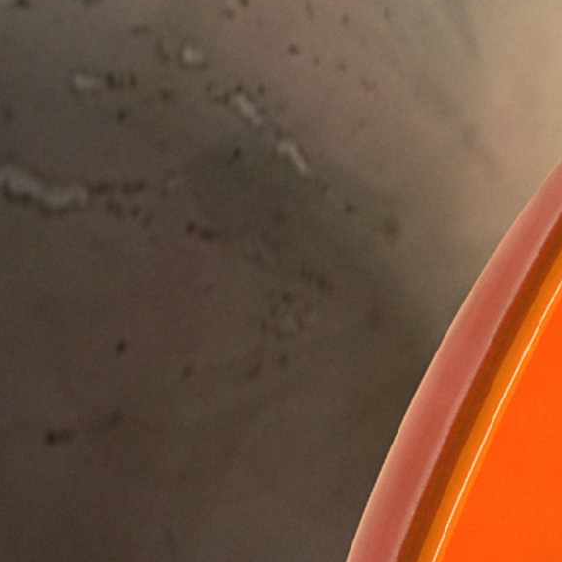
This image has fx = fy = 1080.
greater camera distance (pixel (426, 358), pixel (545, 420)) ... pixel (426, 358)
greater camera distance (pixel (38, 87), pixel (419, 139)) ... pixel (419, 139)
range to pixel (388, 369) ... 8 in
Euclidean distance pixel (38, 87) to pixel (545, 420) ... 3 in
